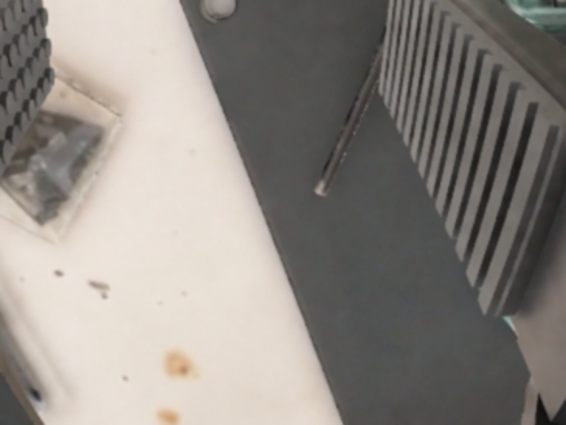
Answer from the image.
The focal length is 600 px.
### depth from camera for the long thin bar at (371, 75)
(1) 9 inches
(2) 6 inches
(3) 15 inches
2

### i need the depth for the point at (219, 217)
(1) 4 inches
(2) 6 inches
2

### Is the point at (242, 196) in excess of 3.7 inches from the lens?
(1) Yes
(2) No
1

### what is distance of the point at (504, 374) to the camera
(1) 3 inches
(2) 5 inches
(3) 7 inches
3

